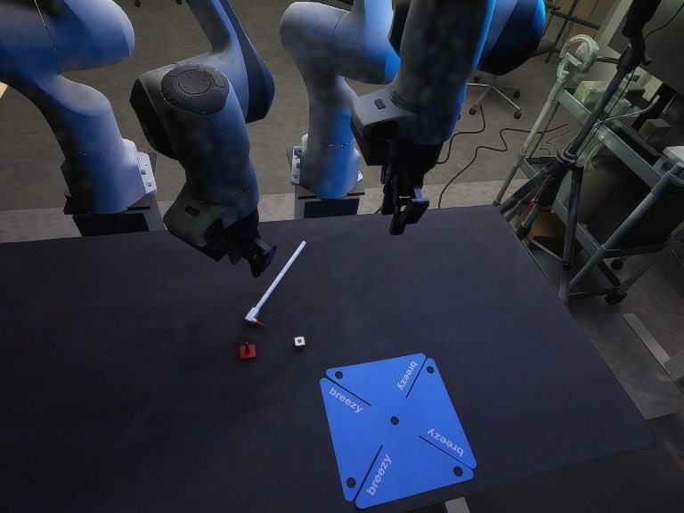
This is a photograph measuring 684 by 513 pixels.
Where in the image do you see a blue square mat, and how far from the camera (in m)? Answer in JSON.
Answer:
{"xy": [348, 418], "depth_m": 0.637}

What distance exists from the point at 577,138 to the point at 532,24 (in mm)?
640

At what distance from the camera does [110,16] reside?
658 mm

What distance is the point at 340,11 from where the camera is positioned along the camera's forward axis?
2.423ft

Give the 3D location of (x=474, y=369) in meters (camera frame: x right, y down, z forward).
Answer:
(0.238, 0.202, 0.720)

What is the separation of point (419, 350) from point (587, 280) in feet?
4.916

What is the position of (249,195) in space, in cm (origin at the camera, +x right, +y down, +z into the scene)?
(-12.0, -8.0, 52.3)

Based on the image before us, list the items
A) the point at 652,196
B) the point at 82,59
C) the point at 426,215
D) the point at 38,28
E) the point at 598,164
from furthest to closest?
1. the point at 598,164
2. the point at 652,196
3. the point at 426,215
4. the point at 82,59
5. the point at 38,28

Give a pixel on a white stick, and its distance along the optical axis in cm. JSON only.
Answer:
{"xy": [253, 315], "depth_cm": 72.7}

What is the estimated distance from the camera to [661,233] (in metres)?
1.543

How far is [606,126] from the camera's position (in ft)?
4.781

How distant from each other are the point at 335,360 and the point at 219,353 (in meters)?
0.199

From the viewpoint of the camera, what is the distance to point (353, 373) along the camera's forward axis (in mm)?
688

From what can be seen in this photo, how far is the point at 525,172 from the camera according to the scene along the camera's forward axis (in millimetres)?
1850

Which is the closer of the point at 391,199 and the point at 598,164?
the point at 391,199

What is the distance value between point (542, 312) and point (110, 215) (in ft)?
3.082

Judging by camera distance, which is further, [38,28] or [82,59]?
[82,59]

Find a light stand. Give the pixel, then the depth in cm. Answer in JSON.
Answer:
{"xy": [548, 186], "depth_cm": 106.9}

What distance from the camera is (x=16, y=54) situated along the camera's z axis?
612mm

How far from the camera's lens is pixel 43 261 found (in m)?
0.769
